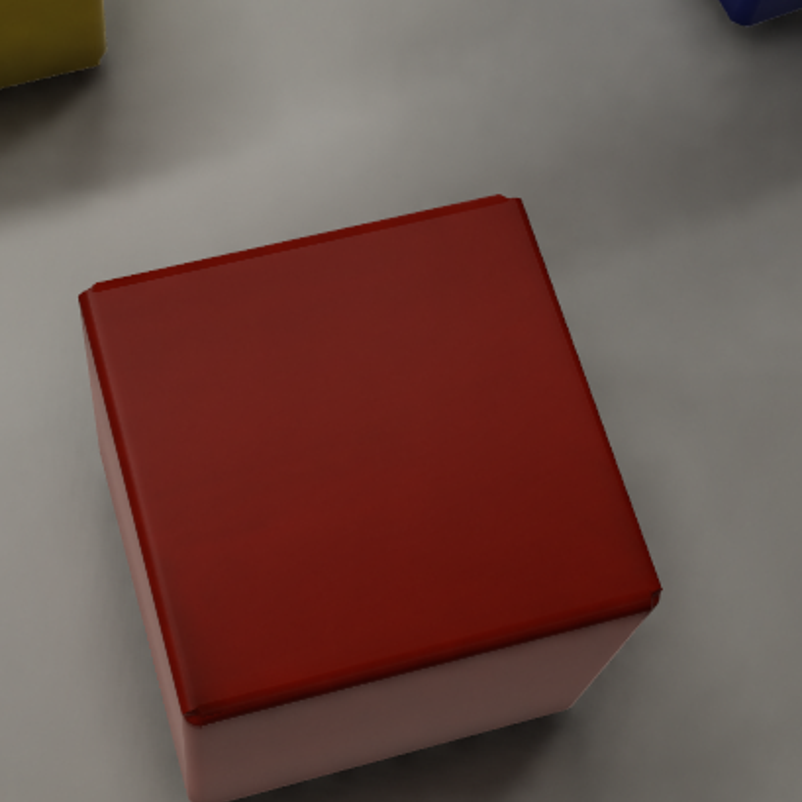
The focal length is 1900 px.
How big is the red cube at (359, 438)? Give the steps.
True span ≈ 6.2 cm
Endpoints: (307, 235), (437, 744)
Span in the image = √((437 - 307)² + (744 - 235)²) = 525 px
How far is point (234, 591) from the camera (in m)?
0.188
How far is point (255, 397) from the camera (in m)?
0.197
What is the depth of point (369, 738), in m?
0.214
